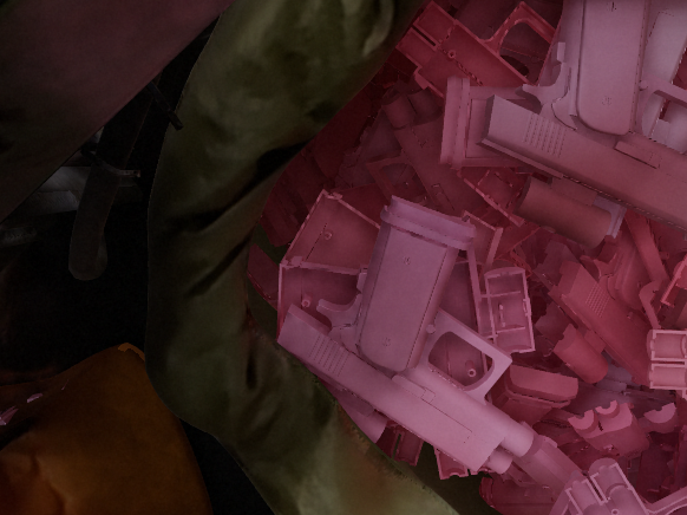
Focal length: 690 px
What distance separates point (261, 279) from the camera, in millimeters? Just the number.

410

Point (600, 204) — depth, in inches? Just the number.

13.8

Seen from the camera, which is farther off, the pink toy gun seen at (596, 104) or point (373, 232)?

point (373, 232)

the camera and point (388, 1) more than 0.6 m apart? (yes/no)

No.

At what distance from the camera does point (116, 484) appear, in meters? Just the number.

0.915

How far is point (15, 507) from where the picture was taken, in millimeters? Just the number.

819

